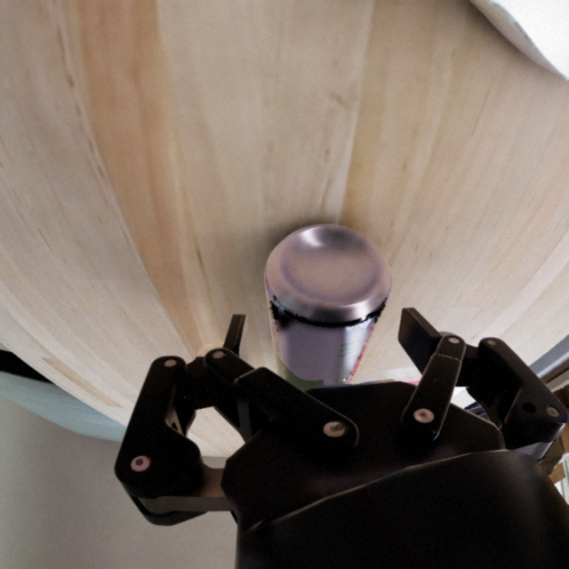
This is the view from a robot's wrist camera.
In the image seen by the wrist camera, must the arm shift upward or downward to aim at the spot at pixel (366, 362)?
down
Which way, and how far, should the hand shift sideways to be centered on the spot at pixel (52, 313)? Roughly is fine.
21 centimetres left
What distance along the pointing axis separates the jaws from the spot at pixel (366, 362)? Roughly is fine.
roughly 7 centimetres
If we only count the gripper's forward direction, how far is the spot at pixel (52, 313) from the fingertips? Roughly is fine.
roughly 2 centimetres
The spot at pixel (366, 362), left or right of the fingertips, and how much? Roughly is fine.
6 centimetres right
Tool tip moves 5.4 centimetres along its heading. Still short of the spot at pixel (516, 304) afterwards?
no
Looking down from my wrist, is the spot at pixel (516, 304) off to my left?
no
